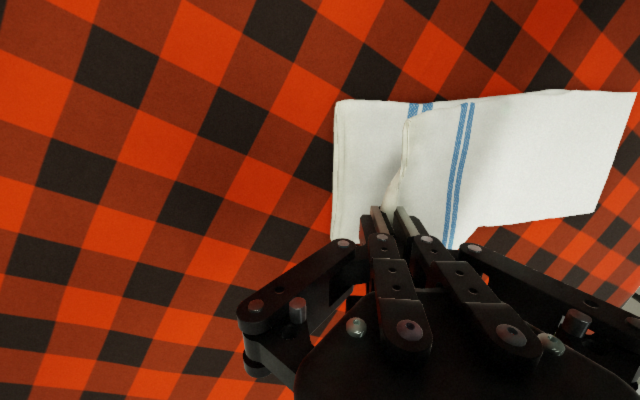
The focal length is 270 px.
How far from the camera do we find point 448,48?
0.738ft

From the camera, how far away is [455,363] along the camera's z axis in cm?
6.8

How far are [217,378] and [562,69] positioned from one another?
0.476 meters

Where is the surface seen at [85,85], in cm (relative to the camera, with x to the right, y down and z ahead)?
(-16.0, -7.8, 18.2)

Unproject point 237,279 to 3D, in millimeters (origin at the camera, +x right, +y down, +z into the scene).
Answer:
(-80, 77, 258)

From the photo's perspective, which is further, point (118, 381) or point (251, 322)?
point (118, 381)

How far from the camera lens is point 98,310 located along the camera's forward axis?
0.785 ft

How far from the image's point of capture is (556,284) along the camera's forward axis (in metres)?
0.095

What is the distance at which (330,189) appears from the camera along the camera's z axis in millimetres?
247

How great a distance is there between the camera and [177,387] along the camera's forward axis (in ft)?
0.947

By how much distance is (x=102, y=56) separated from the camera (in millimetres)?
178

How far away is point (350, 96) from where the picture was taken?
0.726 feet

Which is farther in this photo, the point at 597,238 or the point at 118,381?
the point at 597,238

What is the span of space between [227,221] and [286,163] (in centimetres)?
7.4

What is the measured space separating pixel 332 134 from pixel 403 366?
0.191 m

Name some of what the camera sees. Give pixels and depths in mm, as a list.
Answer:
- white towel (436,148): 174 mm

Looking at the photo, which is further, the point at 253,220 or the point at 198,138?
the point at 253,220

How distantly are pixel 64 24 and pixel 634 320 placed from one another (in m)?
0.308
